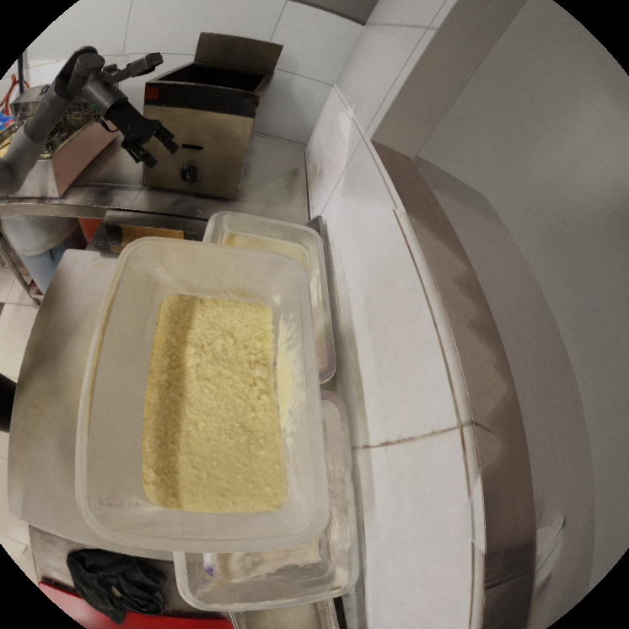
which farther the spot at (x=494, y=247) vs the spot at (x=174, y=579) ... the spot at (x=494, y=247)
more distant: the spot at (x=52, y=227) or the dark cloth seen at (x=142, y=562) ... the spot at (x=52, y=227)
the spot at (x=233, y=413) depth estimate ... 0.322 m
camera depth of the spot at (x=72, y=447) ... 0.286 m
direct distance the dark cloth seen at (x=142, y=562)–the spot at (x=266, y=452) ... 0.336 m
